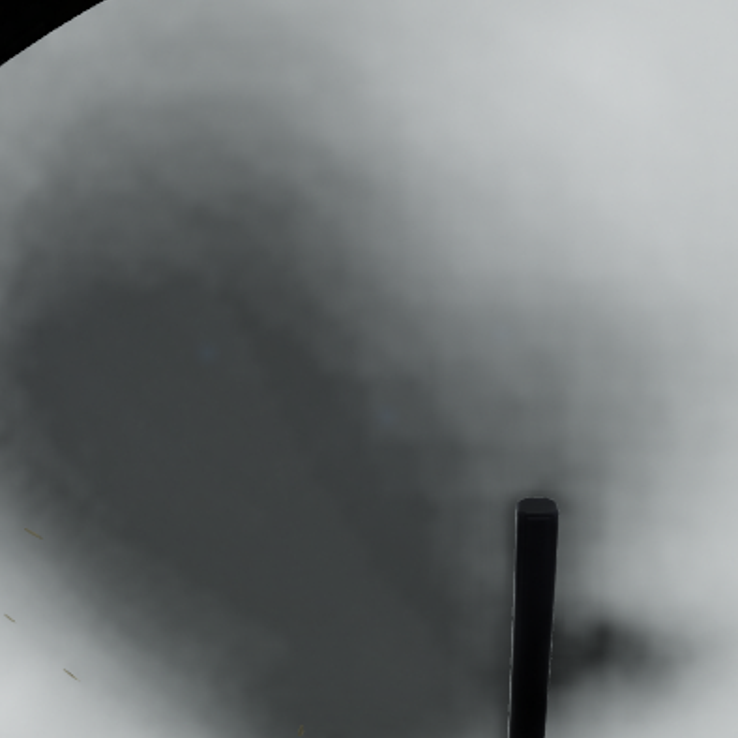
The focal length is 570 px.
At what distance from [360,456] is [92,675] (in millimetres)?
144

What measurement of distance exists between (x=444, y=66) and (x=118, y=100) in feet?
0.239

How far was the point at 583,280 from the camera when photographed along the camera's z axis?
0.343 ft

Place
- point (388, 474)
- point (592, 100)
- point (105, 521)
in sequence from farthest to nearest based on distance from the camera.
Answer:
point (105, 521) > point (388, 474) > point (592, 100)

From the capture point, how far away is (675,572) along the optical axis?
4.66 inches

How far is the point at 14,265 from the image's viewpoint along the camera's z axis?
130 mm

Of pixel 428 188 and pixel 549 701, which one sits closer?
pixel 428 188

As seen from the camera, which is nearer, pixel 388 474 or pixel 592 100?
pixel 592 100

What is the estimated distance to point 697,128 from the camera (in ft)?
0.299

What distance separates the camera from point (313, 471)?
128 mm

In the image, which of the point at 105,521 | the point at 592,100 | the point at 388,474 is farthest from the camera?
the point at 105,521

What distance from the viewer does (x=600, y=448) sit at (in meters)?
0.113

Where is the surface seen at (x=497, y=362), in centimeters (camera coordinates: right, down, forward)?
(2.6, -0.1, 11.3)

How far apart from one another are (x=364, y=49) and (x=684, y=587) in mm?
143

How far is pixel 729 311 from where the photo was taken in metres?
0.100

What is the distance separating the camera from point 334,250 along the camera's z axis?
11.3 centimetres

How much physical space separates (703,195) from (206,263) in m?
0.103

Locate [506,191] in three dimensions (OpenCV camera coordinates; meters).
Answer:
(0.025, -0.034, 0.103)

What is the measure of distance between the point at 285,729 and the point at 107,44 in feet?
0.647

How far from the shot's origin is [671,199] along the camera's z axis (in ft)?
0.316

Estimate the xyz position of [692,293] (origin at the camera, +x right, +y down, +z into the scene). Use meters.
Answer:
(0.064, -0.016, 0.100)

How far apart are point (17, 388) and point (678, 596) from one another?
0.183m
